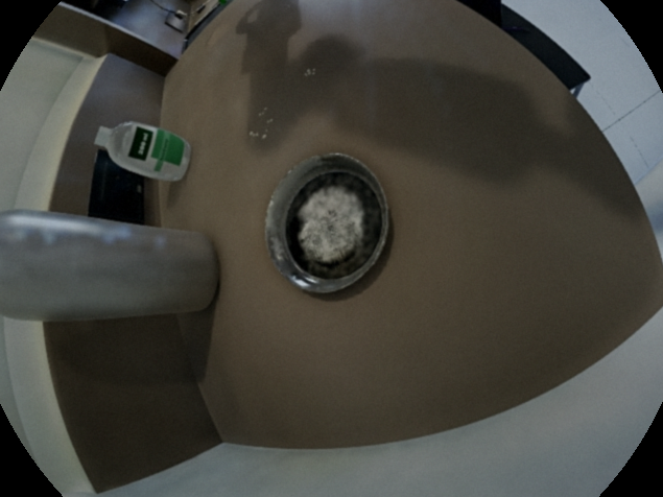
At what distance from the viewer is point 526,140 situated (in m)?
0.12

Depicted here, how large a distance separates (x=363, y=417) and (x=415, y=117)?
221 mm

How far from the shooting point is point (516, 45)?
4.46 inches

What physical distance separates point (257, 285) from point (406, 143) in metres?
0.17

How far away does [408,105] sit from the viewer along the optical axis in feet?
0.52

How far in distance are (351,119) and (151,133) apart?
0.25m

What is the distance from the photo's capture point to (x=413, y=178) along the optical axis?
0.15 metres

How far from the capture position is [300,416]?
18.4 cm

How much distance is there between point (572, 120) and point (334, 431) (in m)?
0.29

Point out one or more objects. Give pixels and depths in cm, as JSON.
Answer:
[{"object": "round steel ashtray", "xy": [316, 209], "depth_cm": 18.5}, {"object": "steel water bottle", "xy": [128, 258], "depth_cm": 15.4}, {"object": "clear soap bottle", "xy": [173, 158], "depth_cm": 26.8}]

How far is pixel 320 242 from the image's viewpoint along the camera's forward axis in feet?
0.60

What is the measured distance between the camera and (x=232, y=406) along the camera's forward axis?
226 mm

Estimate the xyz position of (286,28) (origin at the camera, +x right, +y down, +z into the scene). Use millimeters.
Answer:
(-57, -281, 233)

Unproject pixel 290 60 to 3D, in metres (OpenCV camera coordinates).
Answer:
(-0.045, -0.206, 0.220)

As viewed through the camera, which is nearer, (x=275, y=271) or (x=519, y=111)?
(x=519, y=111)

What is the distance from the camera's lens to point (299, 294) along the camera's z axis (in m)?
0.19

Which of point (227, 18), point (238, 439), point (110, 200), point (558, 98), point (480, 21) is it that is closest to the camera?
point (558, 98)

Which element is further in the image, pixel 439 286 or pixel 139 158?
pixel 139 158
